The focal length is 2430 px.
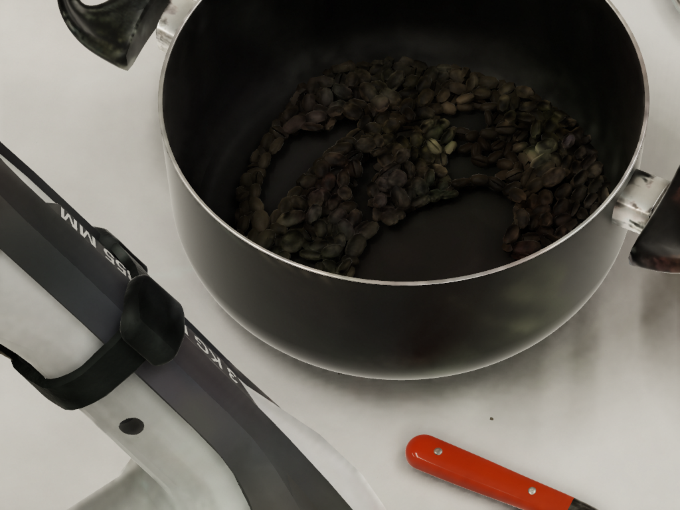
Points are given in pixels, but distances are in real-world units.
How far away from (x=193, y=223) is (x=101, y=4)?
5.27 inches

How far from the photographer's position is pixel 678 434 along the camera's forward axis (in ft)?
3.963

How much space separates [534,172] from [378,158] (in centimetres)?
8.4

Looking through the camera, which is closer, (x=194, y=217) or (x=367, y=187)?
(x=194, y=217)

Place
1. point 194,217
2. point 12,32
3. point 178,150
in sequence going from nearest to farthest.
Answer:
1. point 194,217
2. point 178,150
3. point 12,32

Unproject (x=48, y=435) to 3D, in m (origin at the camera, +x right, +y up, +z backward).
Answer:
(-0.145, -0.090, -1.212)

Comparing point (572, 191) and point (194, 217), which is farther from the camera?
point (572, 191)

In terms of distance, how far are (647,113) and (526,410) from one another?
0.160 metres

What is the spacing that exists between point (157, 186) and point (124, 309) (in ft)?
2.043

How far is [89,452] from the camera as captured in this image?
3.954 feet

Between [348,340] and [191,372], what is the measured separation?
472 mm

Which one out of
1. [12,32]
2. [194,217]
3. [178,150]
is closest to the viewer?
[194,217]

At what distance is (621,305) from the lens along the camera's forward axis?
1257 mm

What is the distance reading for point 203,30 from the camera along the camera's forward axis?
4.135ft

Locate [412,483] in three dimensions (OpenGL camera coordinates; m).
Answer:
(0.036, -0.112, -1.192)

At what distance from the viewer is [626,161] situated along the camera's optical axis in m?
1.269

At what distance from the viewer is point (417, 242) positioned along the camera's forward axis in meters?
1.281

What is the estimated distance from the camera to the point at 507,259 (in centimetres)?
127.3

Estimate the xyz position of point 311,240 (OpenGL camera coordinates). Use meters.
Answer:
(-0.015, 0.008, -1.277)

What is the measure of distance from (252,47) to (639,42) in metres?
0.223

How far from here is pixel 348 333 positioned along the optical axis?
1171 millimetres

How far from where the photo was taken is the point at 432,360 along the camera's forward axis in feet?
3.890
